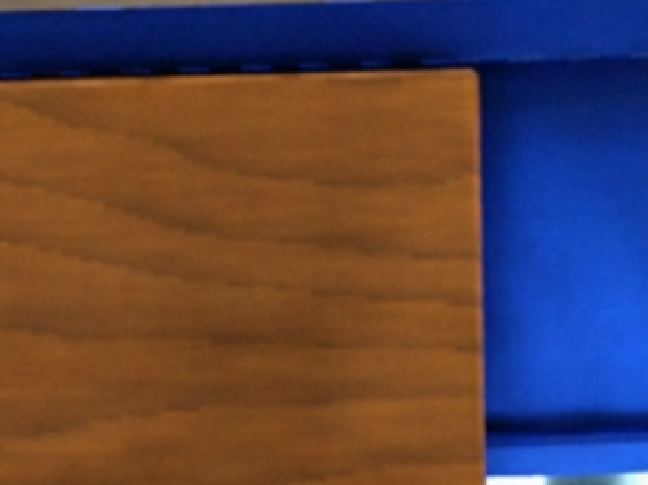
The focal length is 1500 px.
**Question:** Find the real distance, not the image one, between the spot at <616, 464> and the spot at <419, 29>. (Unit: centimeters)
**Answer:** approx 3.4 cm

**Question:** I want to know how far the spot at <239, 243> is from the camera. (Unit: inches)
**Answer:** I'd say 3.5 in.

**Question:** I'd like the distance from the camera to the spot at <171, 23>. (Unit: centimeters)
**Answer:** That's 10.5 cm.

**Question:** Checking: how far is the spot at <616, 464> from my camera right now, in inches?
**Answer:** Its depth is about 4.2 in.

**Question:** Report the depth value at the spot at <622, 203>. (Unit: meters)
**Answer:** 0.109 m or so.

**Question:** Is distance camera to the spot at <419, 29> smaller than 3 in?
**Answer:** No

